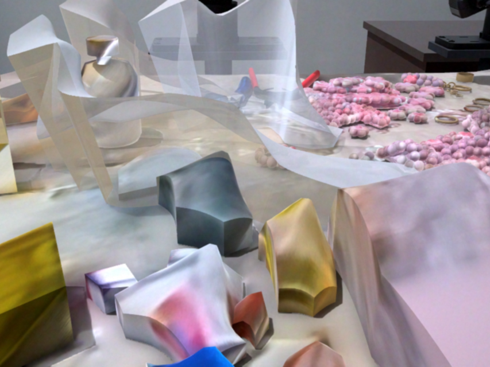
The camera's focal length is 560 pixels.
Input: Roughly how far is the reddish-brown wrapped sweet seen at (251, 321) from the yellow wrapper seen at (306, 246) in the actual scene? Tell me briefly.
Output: ~5.4 cm
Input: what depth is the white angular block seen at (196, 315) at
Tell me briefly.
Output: I'd estimate 24.8 cm.
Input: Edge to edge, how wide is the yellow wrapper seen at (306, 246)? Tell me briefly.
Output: I'd put it at 3.6 cm.
